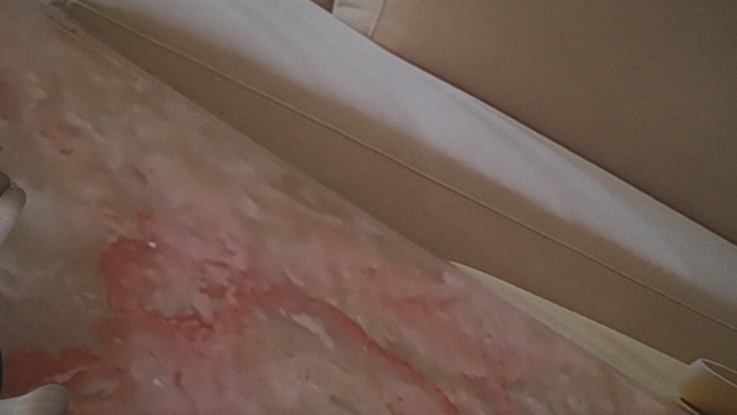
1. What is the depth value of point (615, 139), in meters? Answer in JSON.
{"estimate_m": 0.610}
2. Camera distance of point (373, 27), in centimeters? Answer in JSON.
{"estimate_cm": 58.3}
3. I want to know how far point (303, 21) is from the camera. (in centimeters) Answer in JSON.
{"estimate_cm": 58.8}
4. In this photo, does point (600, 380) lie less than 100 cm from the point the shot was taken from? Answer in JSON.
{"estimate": true}
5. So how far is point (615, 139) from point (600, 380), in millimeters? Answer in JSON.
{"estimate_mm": 238}
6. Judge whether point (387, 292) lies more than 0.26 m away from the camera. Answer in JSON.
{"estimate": true}
